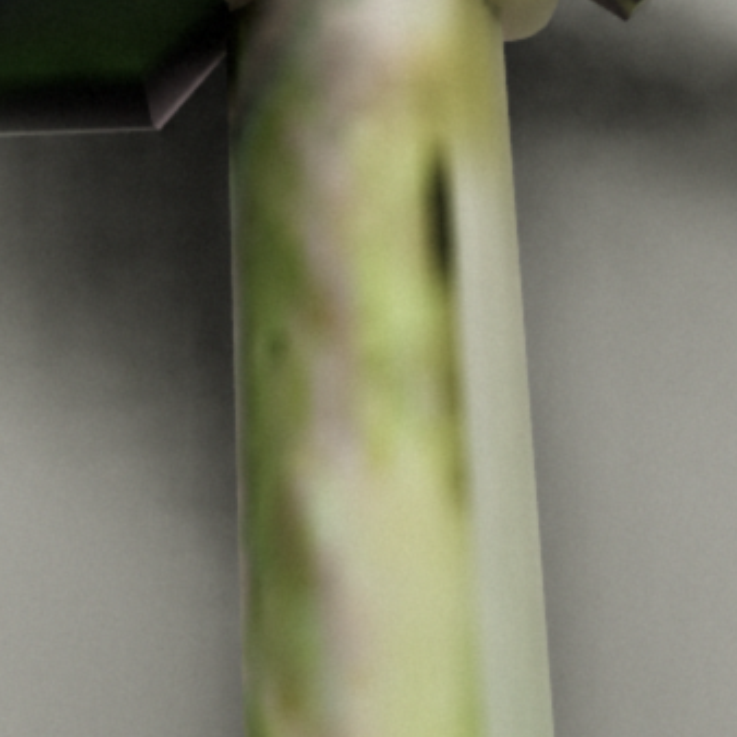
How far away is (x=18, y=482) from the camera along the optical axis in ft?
0.450

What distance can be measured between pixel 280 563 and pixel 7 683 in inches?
1.66

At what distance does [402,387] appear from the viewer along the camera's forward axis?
0.100 meters

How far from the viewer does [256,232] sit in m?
0.104

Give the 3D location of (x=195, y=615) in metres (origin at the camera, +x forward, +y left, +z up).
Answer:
(0.135, 0.013, -0.018)

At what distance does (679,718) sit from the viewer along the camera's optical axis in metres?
0.133

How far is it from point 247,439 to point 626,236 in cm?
4.4

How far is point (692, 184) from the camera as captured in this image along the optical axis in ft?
0.450

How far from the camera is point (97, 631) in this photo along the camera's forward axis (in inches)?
5.34

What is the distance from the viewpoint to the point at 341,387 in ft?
0.330

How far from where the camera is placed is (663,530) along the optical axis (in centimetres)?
13.4

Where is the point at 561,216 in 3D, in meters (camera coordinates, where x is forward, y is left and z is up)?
(0.137, -0.015, 0.011)

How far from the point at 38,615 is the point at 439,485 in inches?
1.86

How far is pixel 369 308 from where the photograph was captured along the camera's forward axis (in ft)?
0.331

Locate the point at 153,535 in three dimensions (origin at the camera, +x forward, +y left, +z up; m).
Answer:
(0.136, 0.016, -0.012)
